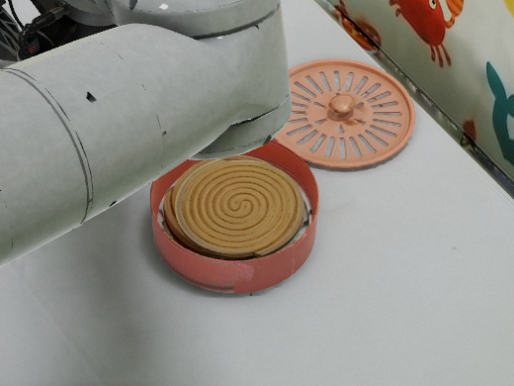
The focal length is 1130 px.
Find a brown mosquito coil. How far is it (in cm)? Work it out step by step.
Pixel: (237, 212)
Endpoints: (174, 204), (304, 212)
Size in the image = √((304 − 174)² + (212 − 204)²) = 130 px
Real size ≈ 12.0 cm
Distance = focal length × real size / size in the image = 1130 × 12.0 / 130 = 104.3 cm
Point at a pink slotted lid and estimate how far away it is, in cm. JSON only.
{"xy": [336, 106], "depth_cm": 119.0}
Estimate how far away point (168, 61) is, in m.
0.621
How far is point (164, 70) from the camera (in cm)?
61.6
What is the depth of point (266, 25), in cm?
67.2
